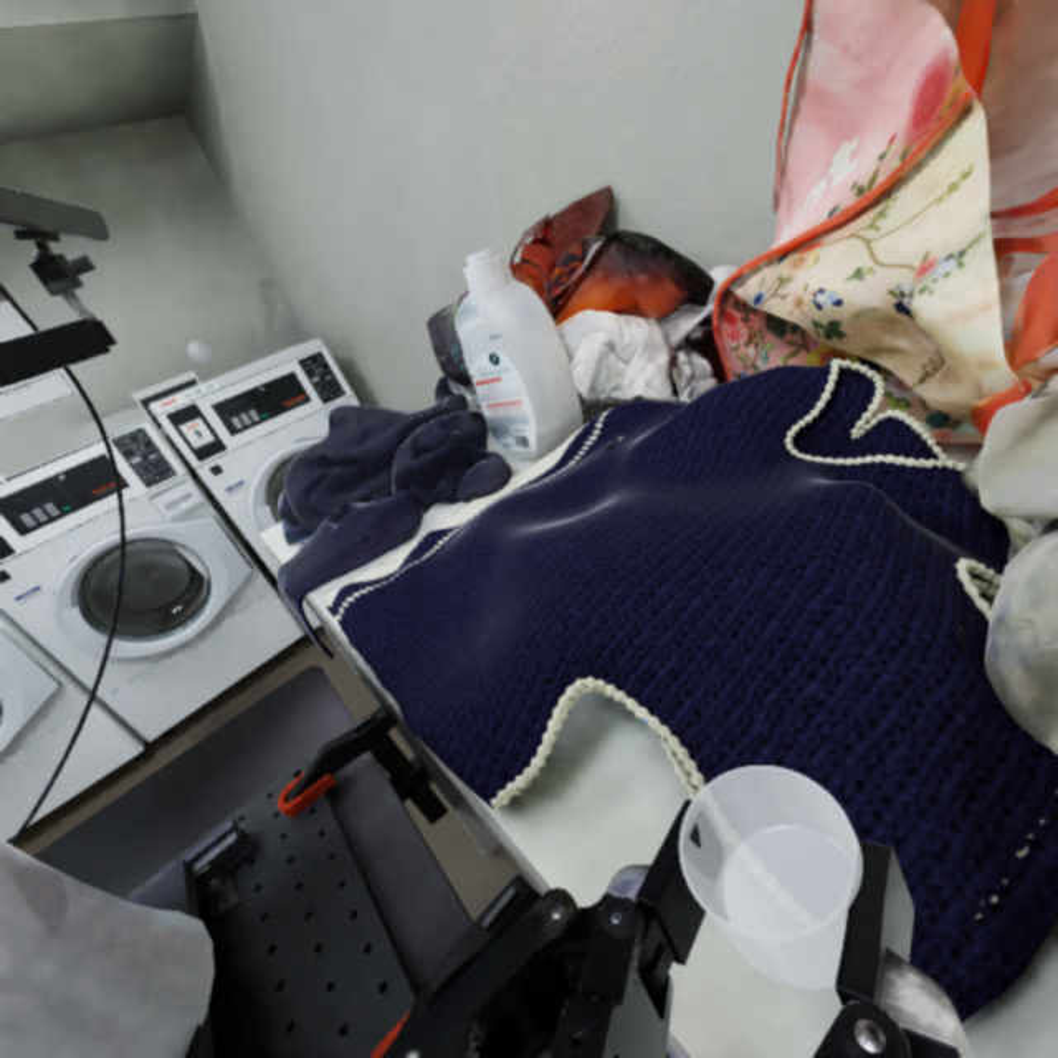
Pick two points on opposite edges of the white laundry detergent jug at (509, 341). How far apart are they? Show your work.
Physical size ≈ 27.3 cm
Endpoints: (478, 253), (549, 452)
Size in pixels = √((549 − 478)² + (452 − 253)²) = 211 px
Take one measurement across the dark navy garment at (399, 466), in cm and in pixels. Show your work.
Physical size ≈ 41.7 cm
Endpoints: (277, 587), (467, 400)
Size in pixels = √((467 − 277)² + (587 − 400)²) = 267 px
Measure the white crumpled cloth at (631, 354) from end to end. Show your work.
Physical size ≈ 13.8 cm
Endpoints: (568, 357), (669, 353)
Size in pixels = √((669 − 568)² + (357 − 353)²) = 101 px
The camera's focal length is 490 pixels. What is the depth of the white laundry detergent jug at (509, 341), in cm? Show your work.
Depth = focal length × physical size ÷ size in pixels = 490 × 27.3 ÷ 211 = 63.4 cm
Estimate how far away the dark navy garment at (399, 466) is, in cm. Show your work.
Depth = focal length × physical size ÷ size in pixels = 490 × 41.7 ÷ 267 = 76.5 cm
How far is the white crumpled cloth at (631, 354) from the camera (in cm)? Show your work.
Depth = focal length × physical size ÷ size in pixels = 490 × 13.8 ÷ 101 = 67.0 cm
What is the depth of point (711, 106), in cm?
67.6
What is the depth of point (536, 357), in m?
0.647
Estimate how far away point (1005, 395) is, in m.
0.296
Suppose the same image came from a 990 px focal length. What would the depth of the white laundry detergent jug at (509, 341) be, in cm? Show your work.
Depth = focal length × physical size ÷ size in pixels = 990 × 27.3 ÷ 211 = 128.1 cm
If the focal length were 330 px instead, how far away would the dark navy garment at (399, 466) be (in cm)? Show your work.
Depth = focal length × physical size ÷ size in pixels = 330 × 41.7 ÷ 267 = 51.5 cm
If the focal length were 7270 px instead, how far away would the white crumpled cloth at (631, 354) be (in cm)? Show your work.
Depth = focal length × physical size ÷ size in pixels = 7270 × 13.8 ÷ 101 = 993.3 cm
